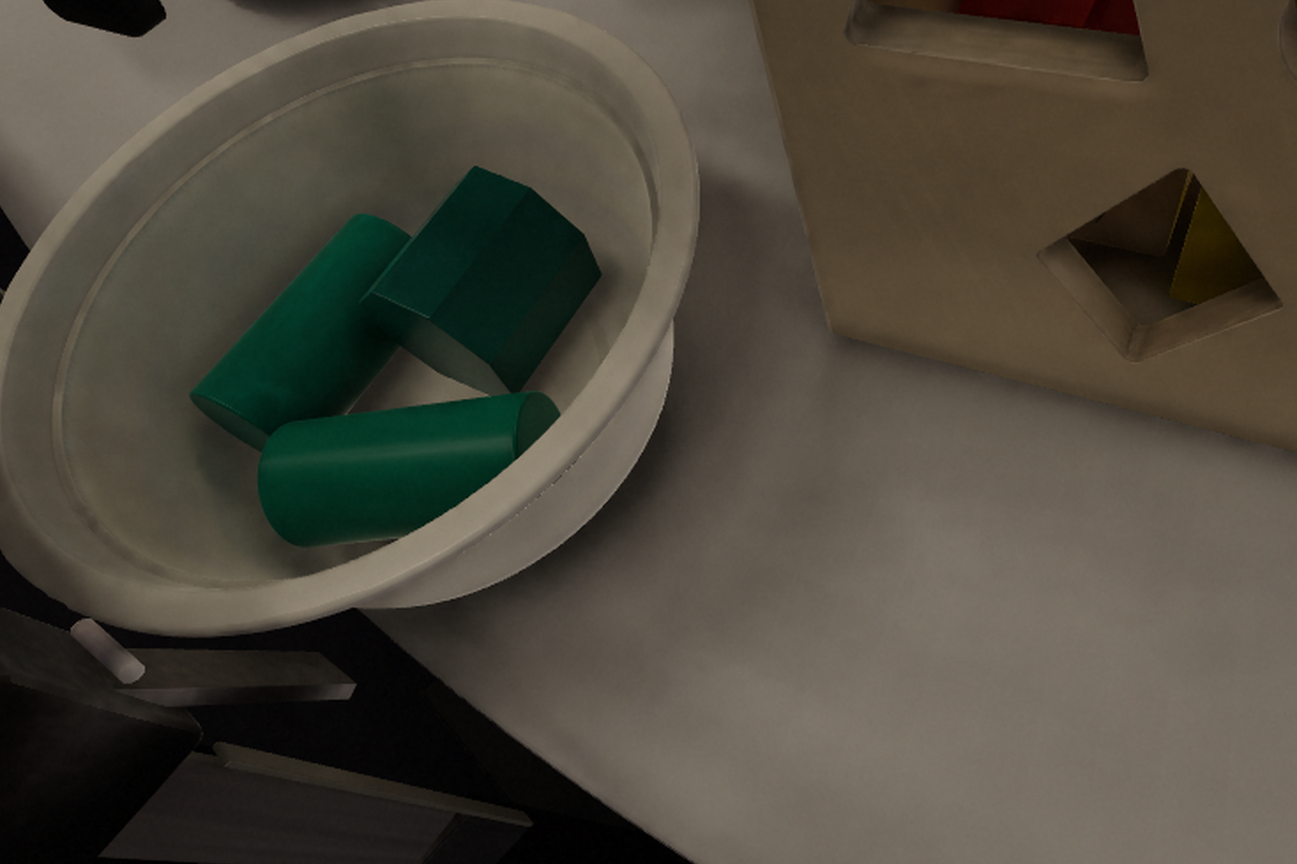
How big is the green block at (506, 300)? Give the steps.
Real span ≈ 4.0 cm
Edges: (418, 229), (555, 340)
Span in pixels = √((555 − 418)² + (340 − 229)²) = 176 px
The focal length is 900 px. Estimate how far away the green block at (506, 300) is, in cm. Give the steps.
Distance from the camera = focal length × real span ÷ span in pixels = 900 × 4.0 ÷ 176 = 20.5 cm
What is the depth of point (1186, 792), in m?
0.16
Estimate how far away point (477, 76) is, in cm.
22.0
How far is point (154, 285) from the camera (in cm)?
21.5
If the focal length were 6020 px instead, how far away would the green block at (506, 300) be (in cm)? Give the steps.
Distance from the camera = focal length × real span ÷ span in pixels = 6020 × 4.0 ÷ 176 = 136.8 cm
